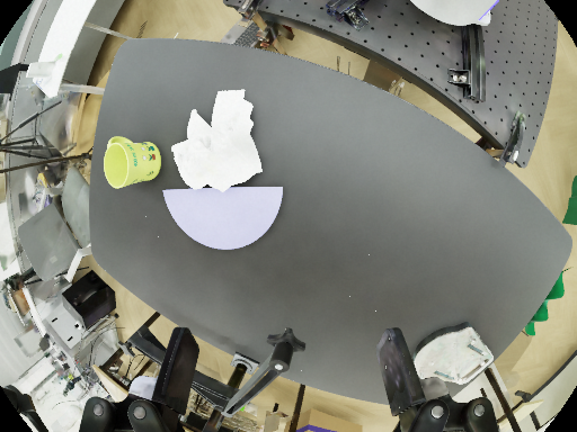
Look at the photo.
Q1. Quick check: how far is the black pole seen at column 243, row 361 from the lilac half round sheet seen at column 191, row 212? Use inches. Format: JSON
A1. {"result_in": 16.0}

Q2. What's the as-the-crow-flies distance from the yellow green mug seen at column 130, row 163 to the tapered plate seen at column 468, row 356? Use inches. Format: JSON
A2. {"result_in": 33.7}

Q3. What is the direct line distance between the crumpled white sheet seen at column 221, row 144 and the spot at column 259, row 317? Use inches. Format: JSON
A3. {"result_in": 14.5}

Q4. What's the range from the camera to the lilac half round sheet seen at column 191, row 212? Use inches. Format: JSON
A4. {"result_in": 17.0}

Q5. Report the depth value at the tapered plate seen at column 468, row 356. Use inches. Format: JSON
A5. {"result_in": 14.8}

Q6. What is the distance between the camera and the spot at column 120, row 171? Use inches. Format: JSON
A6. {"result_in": 15.1}

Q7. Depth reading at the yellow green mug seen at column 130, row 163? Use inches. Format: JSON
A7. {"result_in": 13.1}

